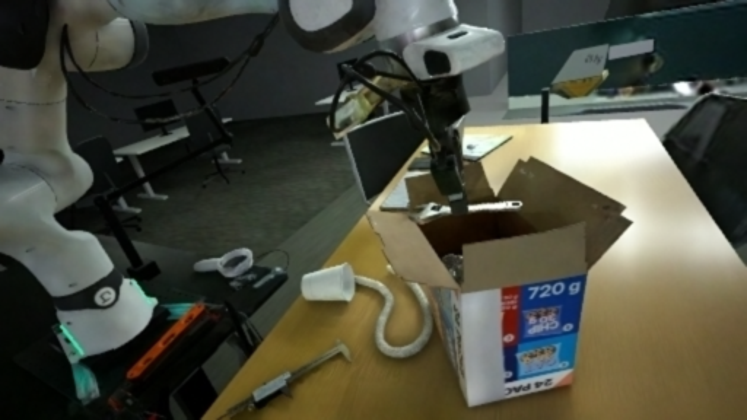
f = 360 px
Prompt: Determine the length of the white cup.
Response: 12.7 cm

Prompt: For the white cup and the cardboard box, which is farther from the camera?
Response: the white cup

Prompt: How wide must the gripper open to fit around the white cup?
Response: 7.1 cm

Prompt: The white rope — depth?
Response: 74.0 cm

